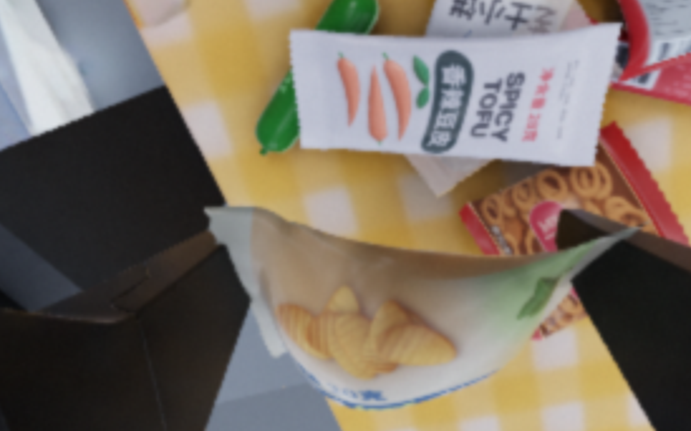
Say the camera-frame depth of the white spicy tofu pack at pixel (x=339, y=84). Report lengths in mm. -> 184 mm
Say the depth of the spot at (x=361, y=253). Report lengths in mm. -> 97 mm
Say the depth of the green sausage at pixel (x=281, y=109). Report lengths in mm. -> 195 mm
